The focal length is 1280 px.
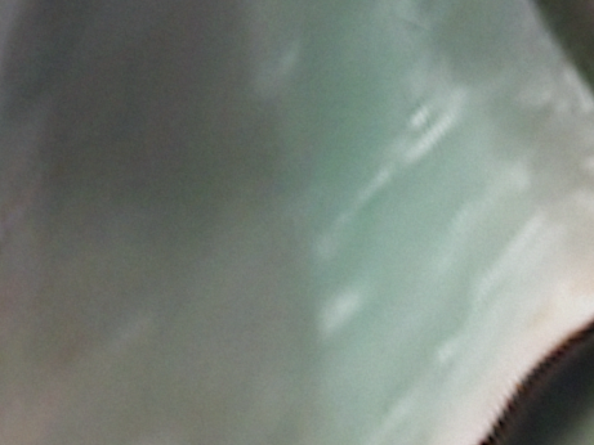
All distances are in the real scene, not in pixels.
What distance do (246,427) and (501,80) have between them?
0.311 ft

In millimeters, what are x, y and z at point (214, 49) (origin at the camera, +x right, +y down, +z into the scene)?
(-17, -35, 265)

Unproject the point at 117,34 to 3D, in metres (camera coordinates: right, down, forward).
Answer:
(-0.038, -0.040, 0.271)

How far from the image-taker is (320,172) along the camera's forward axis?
223 mm

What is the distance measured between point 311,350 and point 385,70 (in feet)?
0.22

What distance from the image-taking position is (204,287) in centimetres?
20.7

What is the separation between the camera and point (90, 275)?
20.3 centimetres

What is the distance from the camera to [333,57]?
0.809 feet

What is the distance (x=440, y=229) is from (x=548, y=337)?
25 mm

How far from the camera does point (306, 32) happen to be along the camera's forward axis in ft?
0.84

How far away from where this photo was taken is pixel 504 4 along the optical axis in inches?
10.49

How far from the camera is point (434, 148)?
225 mm

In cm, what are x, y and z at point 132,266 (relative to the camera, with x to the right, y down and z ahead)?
(-2.7, 0.7, 20.8)

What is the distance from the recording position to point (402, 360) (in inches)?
7.38

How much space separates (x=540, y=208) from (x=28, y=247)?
0.09 metres

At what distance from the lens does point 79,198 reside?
218 millimetres

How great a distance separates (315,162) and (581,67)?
5.5cm
